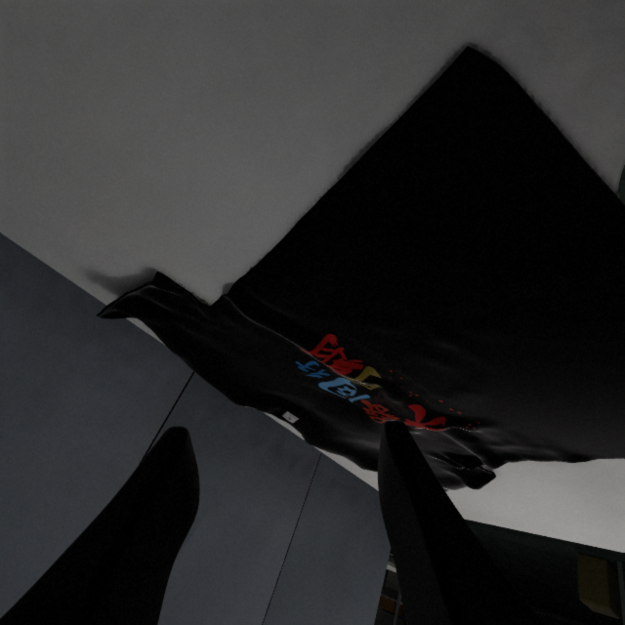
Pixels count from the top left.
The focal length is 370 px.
1. What's the camera depth reading for pixel 488,421 in cm? Digits only.
43.6
2. Does pixel 446,459 appear closer to the camera than pixel 376,144 in this picture?
no
3. Is it pixel 185,375 or pixel 68,168 that's farther from the camera?
pixel 185,375
4. camera distance: pixel 45,358 less than pixel 400,534?
no
5. Pixel 376,144 is how far from pixel 185,375 in cm? Digits only.
64.0
6. Work out how far pixel 68,168 is from pixel 45,358. (Unit: cm) Digits only.
36.9
